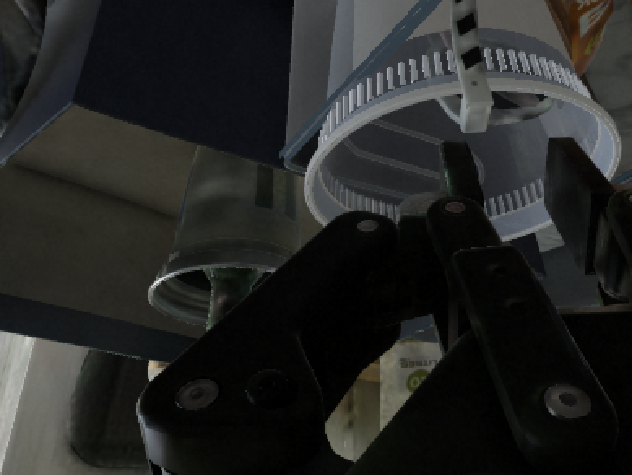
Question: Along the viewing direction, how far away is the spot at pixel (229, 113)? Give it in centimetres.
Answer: 26.1 cm

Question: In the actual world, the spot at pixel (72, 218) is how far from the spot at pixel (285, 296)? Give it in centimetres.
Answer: 44.1 cm

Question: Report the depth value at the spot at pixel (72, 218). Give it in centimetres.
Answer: 50.5 cm

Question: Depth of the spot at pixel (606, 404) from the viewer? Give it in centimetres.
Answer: 7.1 cm

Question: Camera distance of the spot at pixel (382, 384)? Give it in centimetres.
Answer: 194.4 cm

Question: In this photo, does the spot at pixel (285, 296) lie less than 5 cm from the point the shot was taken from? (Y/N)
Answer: N

